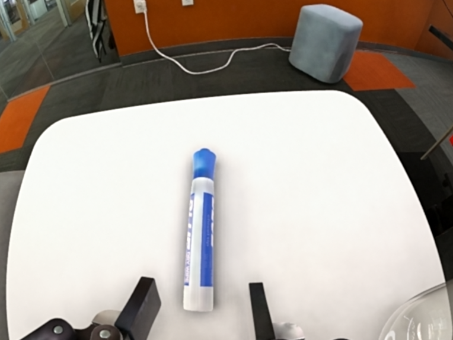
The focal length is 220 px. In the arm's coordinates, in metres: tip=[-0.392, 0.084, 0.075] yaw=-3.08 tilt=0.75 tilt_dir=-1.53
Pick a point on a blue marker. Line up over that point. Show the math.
Blue marker: at (197, 286)
Going straight down, the gripper lands at: (204, 291)
Offset right in the image: about -0.004 m
Offset up in the image: about 0.003 m
Image right, in the arm's axes = (cos(yaw), sin(yaw)) = (cos(-3.08), sin(-3.08)) = (-0.998, -0.062)
Image up, in the arm's axes = (-sin(yaw), cos(yaw)) = (0.062, -0.998)
Move = offset right * image right + offset up * image up = -0.004 * (-0.998, -0.062) + 0.003 * (0.062, -0.998) = (0.004, -0.003) m
Goal = tip + move = (-0.392, 0.084) + (0.004, -0.003) = (-0.388, 0.081) m
Length of the move = sqrt(0.004^2 + (-0.003)^2) = 0.005 m
Lined up before moving (within 0.02 m)? 0.005 < 0.02, so yes
